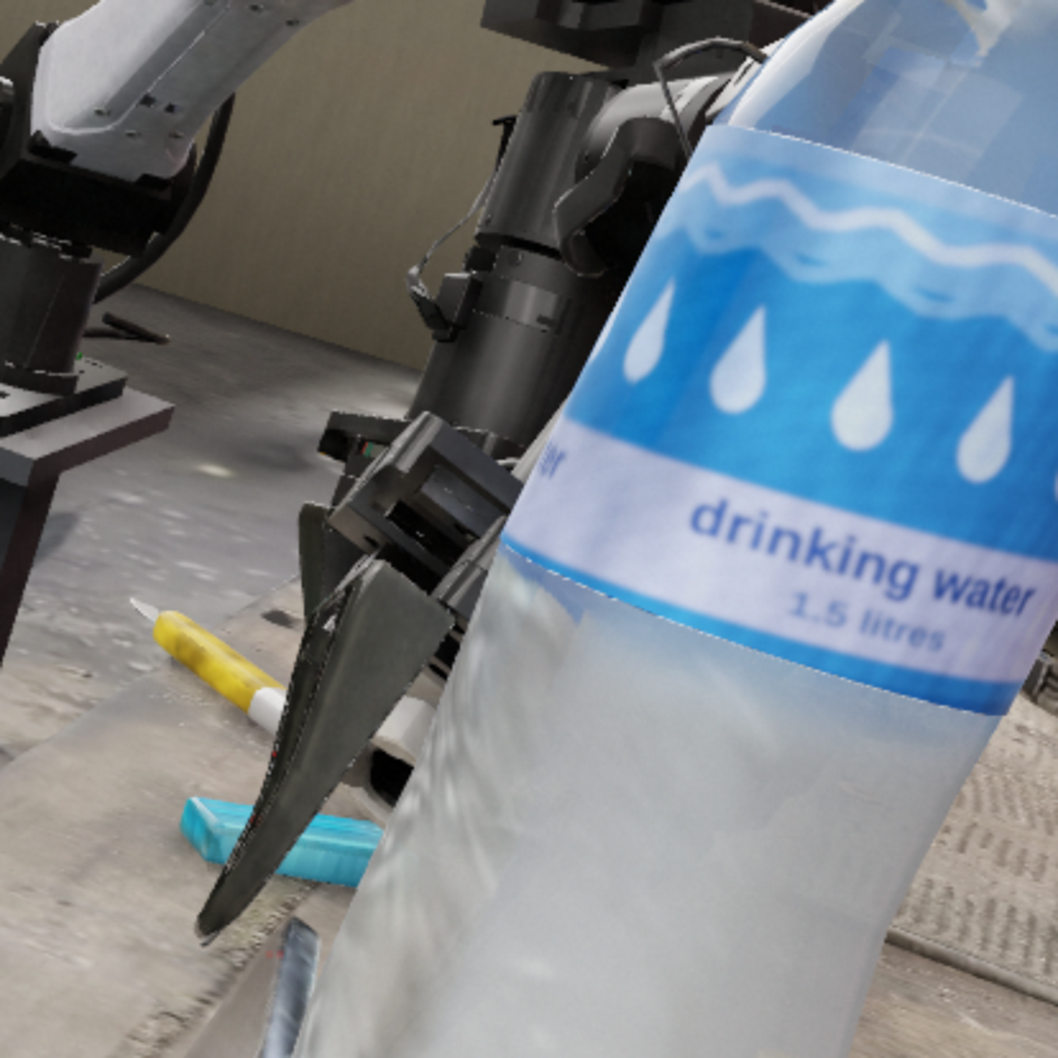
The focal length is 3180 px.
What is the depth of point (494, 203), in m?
0.877
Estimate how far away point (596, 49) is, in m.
0.879
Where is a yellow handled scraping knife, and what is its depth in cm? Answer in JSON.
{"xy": [267, 709], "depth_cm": 101.1}
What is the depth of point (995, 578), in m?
0.486
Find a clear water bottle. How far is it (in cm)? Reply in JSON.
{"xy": [681, 905], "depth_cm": 49.1}
